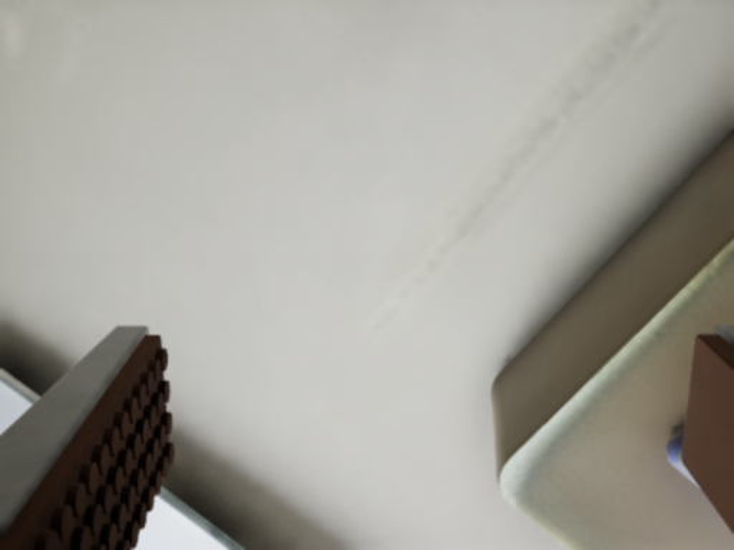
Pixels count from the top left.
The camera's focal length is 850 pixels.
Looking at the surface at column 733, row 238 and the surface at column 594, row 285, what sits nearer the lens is the surface at column 733, row 238.
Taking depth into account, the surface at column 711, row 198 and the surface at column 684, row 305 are 0.023 meters apart.
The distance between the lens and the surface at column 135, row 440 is 0.102 meters.
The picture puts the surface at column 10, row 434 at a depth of 0.087 meters.
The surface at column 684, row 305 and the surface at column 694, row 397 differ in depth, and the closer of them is the surface at column 694, row 397.
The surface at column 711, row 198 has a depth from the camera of 0.153 meters.
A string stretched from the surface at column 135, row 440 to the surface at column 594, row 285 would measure 0.105 meters.
